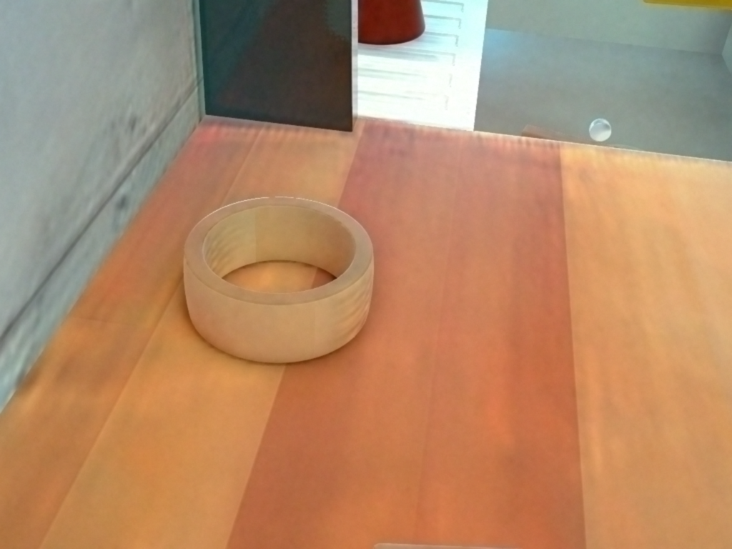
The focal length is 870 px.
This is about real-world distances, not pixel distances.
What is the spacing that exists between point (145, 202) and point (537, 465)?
122 millimetres

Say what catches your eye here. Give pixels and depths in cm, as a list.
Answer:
- pale wooden ring (256, 233): 20.3 cm

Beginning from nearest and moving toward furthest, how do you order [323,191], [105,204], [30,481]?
[30,481], [105,204], [323,191]

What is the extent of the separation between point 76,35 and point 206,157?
0.075 m

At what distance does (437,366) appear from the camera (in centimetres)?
18.3

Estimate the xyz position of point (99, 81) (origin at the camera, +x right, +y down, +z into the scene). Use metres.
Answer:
(-0.058, -0.042, 0.189)

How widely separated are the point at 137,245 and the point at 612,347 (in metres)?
0.113

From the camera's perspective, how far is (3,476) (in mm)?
154

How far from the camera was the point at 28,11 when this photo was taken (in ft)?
0.510

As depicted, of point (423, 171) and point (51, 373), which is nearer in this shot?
point (51, 373)

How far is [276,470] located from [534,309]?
7.4 centimetres

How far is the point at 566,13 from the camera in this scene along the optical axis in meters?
0.579

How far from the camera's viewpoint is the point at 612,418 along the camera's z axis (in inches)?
6.85

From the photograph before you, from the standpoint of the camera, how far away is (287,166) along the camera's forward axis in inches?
9.69

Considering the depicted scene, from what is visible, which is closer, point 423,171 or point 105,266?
point 105,266

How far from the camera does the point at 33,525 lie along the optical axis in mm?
146

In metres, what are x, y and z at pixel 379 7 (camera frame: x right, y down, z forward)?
(0.005, -0.096, 0.313)

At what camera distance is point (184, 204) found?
22.7 cm
